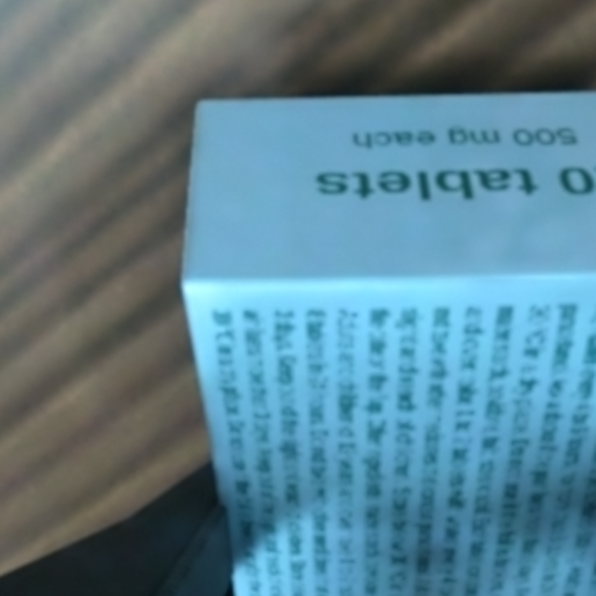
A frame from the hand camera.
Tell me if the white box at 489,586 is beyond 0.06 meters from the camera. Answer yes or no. Yes
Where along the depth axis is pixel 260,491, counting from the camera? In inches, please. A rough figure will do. Approximately 4 inches
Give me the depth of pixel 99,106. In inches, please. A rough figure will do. Approximately 5 inches
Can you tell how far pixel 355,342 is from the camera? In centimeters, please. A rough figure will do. Approximately 9 centimeters
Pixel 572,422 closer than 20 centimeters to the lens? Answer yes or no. Yes
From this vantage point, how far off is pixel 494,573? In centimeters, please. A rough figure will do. Approximately 11 centimeters
